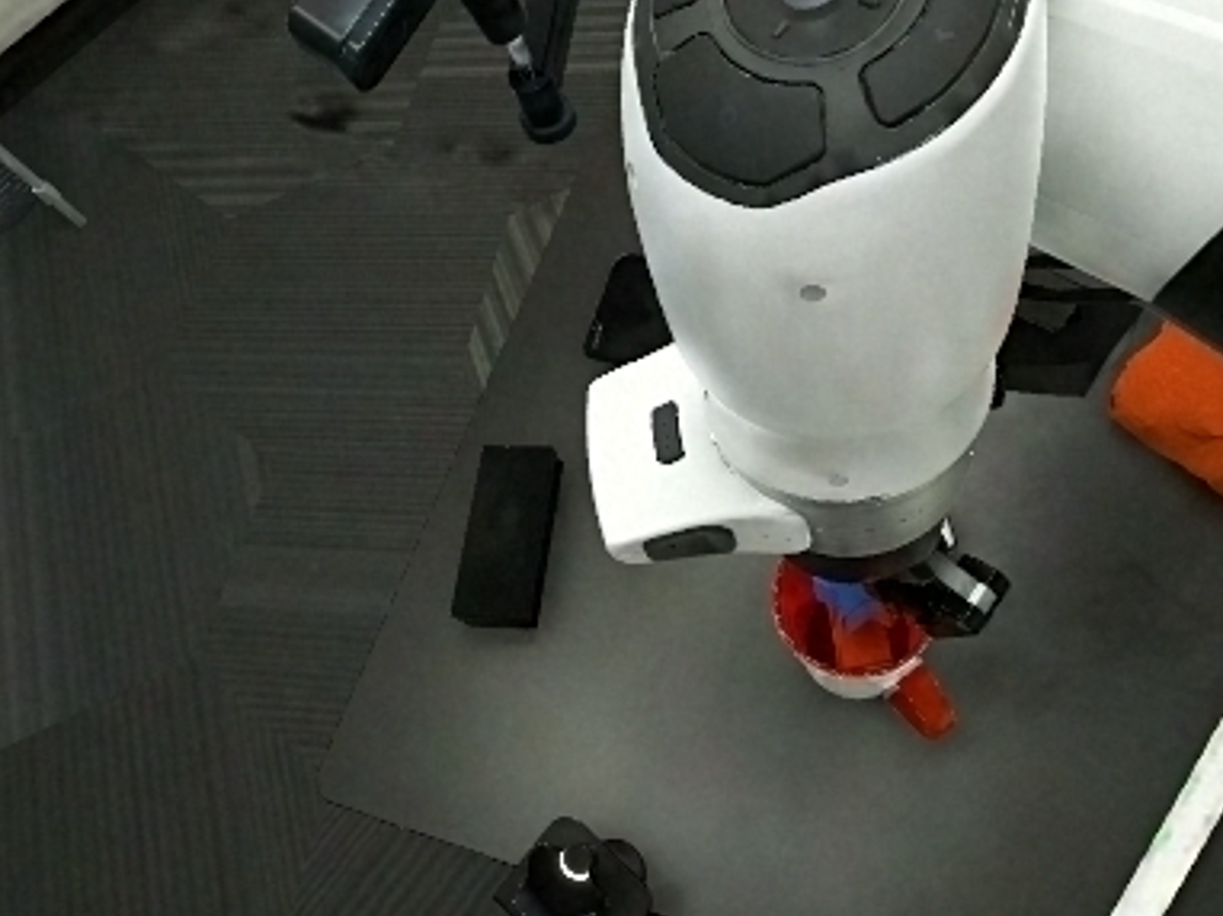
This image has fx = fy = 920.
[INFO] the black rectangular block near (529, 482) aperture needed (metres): 0.056
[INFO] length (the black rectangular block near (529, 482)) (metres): 0.130
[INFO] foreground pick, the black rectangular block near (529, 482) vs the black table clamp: black table clamp
